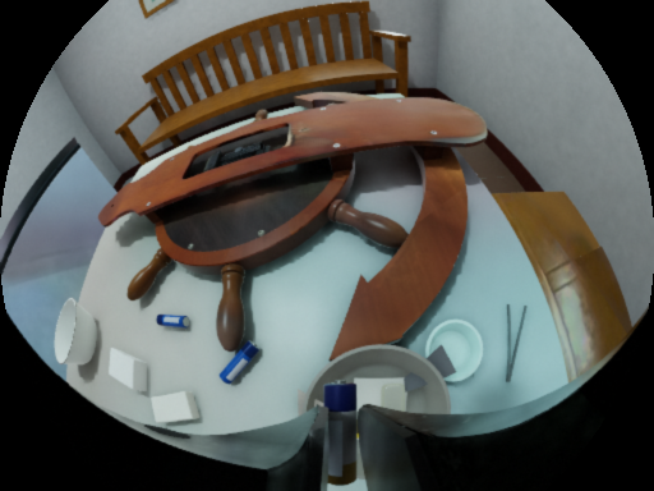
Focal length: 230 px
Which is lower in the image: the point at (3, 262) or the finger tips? the finger tips
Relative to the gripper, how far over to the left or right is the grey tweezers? right 17.3 centimetres
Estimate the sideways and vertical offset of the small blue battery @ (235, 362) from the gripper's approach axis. left 8.9 centimetres and down 5.9 centimetres
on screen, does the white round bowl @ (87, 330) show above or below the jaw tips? above
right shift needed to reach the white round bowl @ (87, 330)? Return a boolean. false
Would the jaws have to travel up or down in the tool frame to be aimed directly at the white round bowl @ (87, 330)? down
